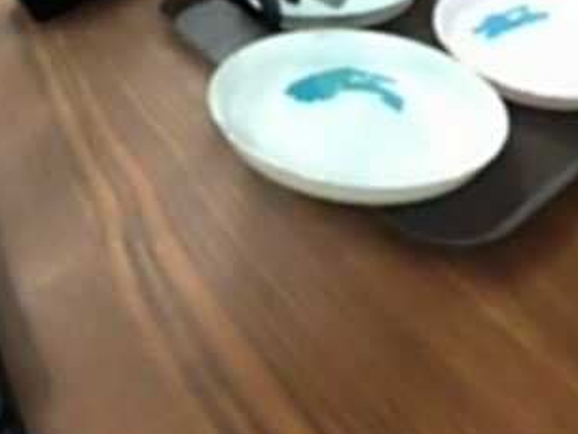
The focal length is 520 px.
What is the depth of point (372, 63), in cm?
39.1
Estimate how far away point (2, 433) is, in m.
0.185
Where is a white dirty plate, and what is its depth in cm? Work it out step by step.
Pixel: (440, 124)
Edge pixels: (210, 87), (501, 145)
Size in the image = √((501 - 210)² + (145 - 87)²) = 297 px
True size ≈ 18.1 cm
Distance from the camera = focal length · true size / size in the image = 520 · 18.1 / 297 = 31.7 cm
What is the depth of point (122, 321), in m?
0.251
